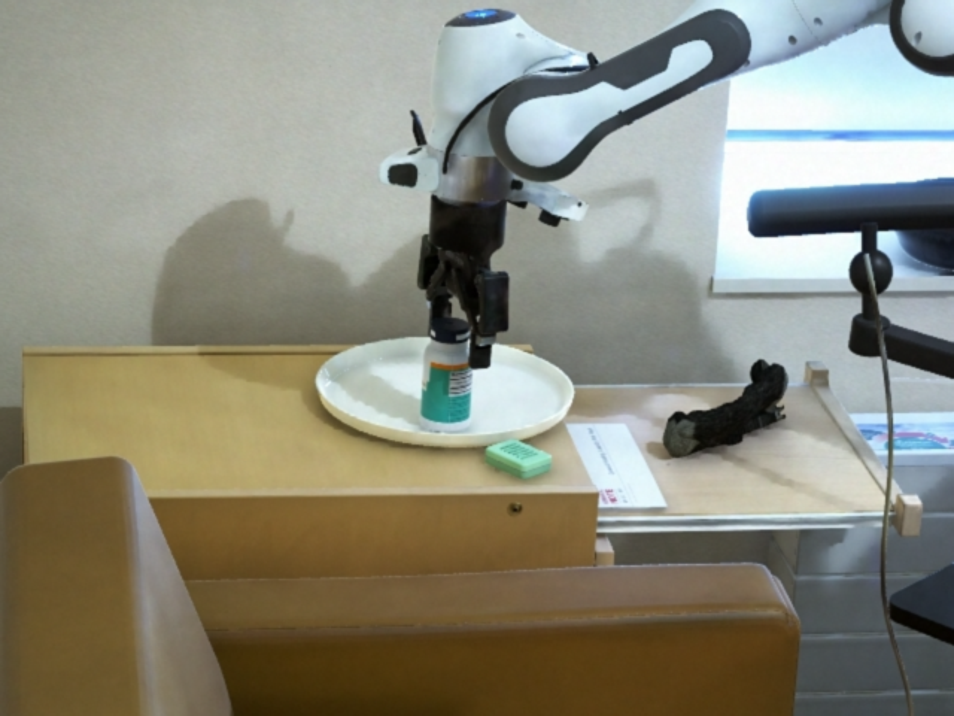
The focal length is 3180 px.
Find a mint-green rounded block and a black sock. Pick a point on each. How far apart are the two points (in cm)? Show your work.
Mint-green rounded block: at (506, 460), depth ≈ 309.7 cm
Black sock: at (734, 415), depth ≈ 322.8 cm
Offset across the image ≈ 23.7 cm
Depth offset = 322.8 − 309.7 = 13.1 cm
Distance = √(offset across the image² + depth offset²) = √(23.7² + 13.1²) = 27.1 cm
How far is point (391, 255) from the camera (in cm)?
346.4
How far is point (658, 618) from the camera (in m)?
2.913
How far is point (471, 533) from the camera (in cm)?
305.8
